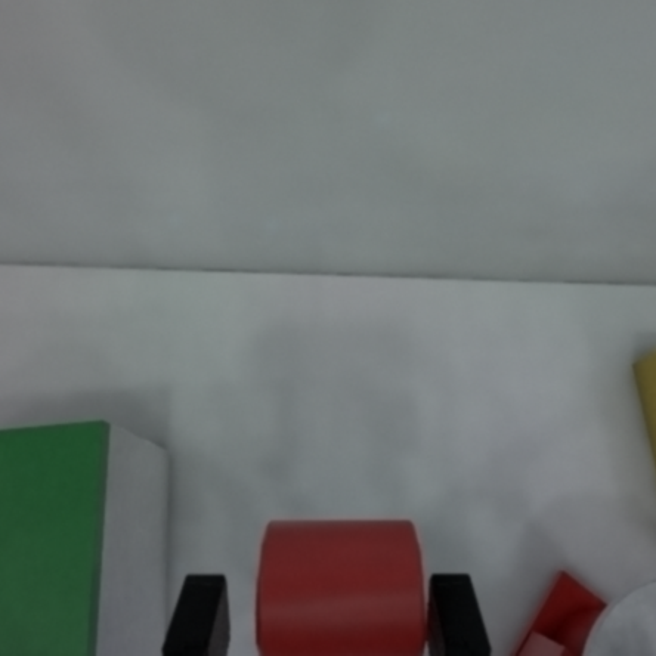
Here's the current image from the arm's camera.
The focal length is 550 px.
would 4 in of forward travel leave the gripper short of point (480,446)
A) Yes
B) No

A

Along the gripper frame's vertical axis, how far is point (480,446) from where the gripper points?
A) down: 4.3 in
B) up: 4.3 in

A

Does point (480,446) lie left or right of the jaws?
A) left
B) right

B

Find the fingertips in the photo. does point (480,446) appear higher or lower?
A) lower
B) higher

B

